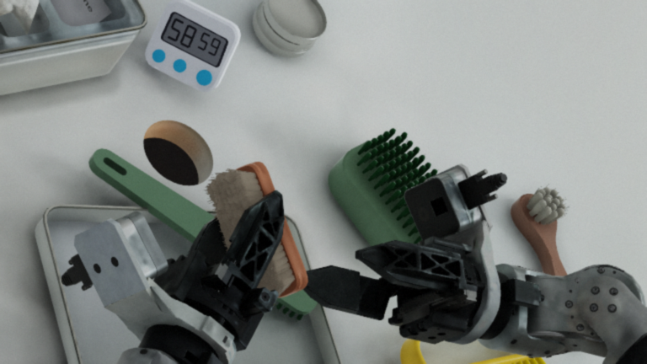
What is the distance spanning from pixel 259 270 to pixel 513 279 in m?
0.206

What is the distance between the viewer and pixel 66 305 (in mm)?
1269

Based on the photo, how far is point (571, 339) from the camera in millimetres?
1301

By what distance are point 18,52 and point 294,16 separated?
297 millimetres

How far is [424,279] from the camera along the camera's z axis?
4.020ft

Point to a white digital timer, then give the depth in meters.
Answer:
[206,35], 1.436 meters

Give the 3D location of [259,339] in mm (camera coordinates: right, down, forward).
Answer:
(-47, 115, 1367)

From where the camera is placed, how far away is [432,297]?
4.130 ft

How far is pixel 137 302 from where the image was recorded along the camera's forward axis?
1125mm

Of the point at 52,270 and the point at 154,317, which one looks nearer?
the point at 154,317

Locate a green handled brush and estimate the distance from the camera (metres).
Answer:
(134, 183), 1.354 metres

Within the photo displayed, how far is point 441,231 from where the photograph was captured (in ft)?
4.257

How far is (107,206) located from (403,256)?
0.793ft

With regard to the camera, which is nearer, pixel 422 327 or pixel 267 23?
pixel 422 327

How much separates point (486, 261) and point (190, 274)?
0.237 meters

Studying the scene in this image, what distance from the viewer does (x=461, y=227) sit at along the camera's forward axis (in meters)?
1.285

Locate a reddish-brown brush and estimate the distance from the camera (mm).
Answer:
(532, 217), 1572 mm

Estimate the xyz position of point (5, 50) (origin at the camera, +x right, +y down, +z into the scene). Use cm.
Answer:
(-22.2, -9.2, 130.6)

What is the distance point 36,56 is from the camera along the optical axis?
1.339 m
